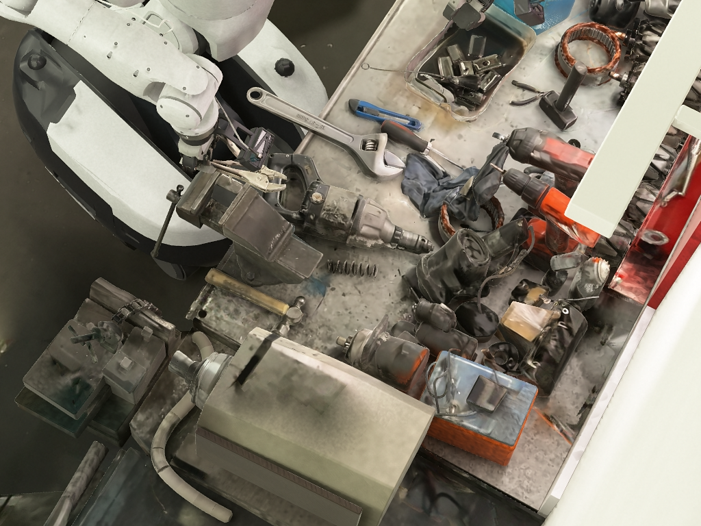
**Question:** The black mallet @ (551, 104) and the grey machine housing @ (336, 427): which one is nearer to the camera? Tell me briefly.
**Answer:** The grey machine housing is in front.

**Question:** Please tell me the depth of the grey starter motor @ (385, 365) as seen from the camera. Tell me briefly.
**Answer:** The camera is 2.61 m from the grey starter motor @ (385, 365).

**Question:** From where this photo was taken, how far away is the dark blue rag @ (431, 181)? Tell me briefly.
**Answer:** Close to 2.86 m.

